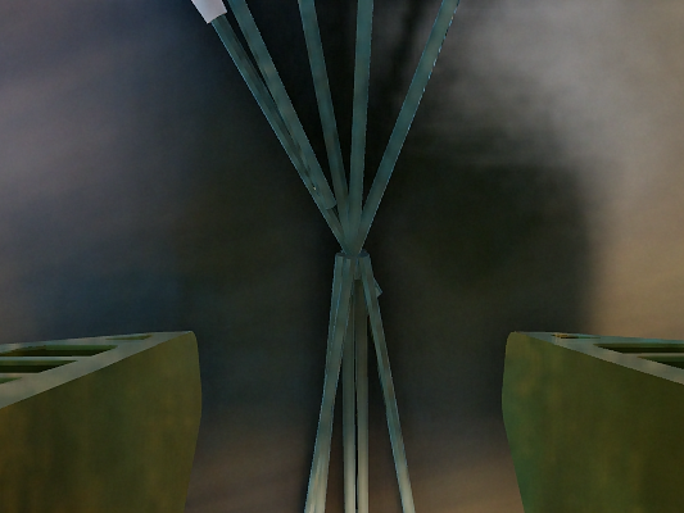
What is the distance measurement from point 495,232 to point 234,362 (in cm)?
5.2

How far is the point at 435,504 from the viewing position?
0.409 feet

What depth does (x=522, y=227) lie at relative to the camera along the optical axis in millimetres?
103

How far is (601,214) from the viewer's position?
102 mm

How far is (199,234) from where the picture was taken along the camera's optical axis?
0.104 m

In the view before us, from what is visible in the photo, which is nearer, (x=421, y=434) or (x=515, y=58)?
(x=515, y=58)

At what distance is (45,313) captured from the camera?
11.0 cm

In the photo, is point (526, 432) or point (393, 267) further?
point (393, 267)

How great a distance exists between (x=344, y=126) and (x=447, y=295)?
0.113 feet

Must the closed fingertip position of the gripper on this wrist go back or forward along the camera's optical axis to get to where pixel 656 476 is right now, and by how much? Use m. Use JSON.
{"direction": "back", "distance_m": 0.048}

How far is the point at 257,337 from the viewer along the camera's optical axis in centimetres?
11.1

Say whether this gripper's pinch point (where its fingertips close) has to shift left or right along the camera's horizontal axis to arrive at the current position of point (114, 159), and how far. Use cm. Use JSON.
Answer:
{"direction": "left", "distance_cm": 3.9}

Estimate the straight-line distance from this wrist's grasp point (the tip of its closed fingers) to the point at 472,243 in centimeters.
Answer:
2.9

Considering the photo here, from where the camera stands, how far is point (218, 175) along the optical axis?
10.1 centimetres

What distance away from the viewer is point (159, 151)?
99 mm

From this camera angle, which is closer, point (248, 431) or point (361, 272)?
point (361, 272)

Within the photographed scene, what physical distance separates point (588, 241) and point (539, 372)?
35 millimetres

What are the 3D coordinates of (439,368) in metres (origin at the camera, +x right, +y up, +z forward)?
(0.018, -0.021, 0.113)

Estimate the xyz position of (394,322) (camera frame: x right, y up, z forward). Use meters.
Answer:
(0.009, -0.012, 0.110)

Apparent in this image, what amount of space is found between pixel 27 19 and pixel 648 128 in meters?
0.097

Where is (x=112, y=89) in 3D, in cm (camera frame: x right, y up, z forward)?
(-3.6, 2.6, 9.6)

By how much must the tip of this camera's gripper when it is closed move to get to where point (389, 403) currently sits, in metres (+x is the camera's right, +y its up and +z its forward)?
(0.007, -0.009, 0.011)

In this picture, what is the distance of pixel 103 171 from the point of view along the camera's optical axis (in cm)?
10.0

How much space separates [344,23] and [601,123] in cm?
4.3
